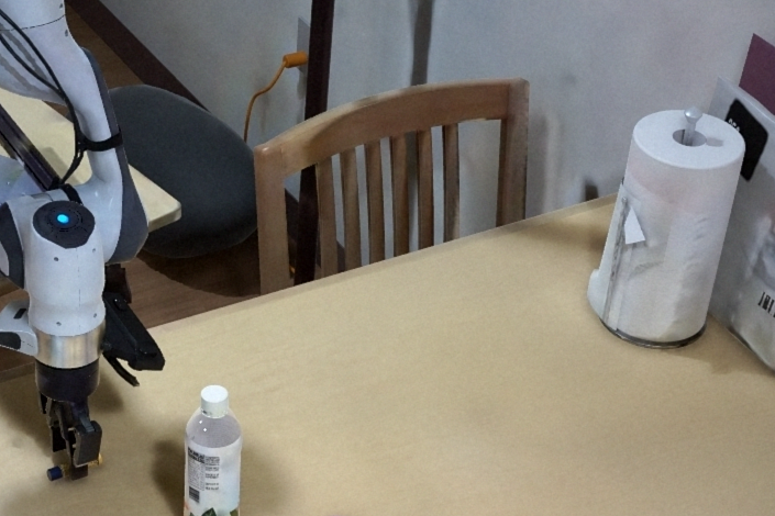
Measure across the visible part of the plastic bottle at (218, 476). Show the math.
Real size ≈ 6.2 cm
Endpoints: (184, 476), (239, 477)
Size in pixels = √((239 − 184)² + (477 − 476)²) = 55 px
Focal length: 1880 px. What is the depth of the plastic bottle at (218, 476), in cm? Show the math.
Distance from the camera = focal length × real size / size in pixels = 1880 × 6.2 / 55 = 211.9 cm
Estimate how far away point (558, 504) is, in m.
2.260
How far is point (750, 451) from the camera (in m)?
2.344
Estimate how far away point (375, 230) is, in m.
2.885
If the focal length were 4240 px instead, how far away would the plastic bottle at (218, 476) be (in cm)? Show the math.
Distance from the camera = focal length × real size / size in pixels = 4240 × 6.2 / 55 = 478.0 cm
